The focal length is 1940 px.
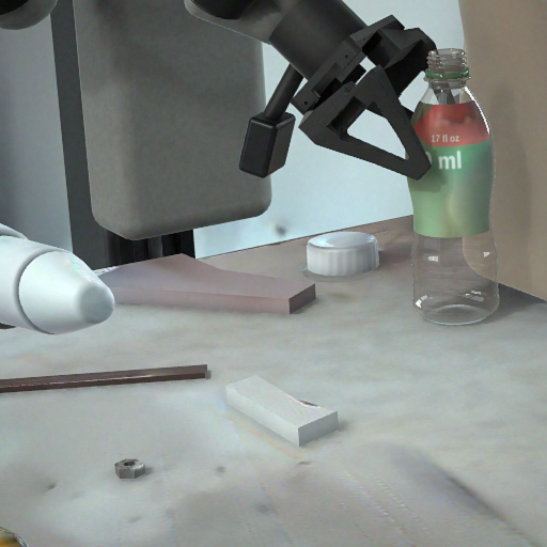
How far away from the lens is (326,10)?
1.336m

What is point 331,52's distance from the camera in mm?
1332

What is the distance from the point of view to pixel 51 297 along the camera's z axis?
736 millimetres

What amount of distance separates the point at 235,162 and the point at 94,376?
0.624 metres

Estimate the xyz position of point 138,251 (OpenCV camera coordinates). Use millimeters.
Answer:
(-140, -23, 2000)

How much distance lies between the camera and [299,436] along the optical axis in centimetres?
115.4

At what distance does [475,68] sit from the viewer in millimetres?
1406

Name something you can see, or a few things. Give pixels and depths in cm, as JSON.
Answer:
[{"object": "dark reddish-brown flat bar", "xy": [175, 373], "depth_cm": 128.6}, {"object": "white screw cap", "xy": [344, 254], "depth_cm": 149.4}, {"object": "pinkish flat tapered slab", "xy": [151, 278], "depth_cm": 147.8}, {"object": "clear plastic bottle", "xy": [466, 271], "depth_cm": 134.3}, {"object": "steel nut", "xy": [136, 470], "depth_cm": 112.3}, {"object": "white angular block", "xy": [301, 413], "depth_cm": 117.4}]

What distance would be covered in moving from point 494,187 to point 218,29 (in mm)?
510

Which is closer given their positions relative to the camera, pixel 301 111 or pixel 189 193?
pixel 301 111

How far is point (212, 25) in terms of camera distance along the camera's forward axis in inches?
72.37

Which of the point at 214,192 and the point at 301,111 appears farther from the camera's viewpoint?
the point at 214,192

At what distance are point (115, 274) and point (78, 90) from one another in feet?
1.683

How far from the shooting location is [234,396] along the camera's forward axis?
1.224 meters

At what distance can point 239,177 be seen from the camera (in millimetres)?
1889

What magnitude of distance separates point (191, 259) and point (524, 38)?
1.094ft

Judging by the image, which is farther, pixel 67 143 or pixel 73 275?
pixel 67 143

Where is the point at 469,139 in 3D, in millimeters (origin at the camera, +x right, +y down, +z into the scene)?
(134, -91, 1319)
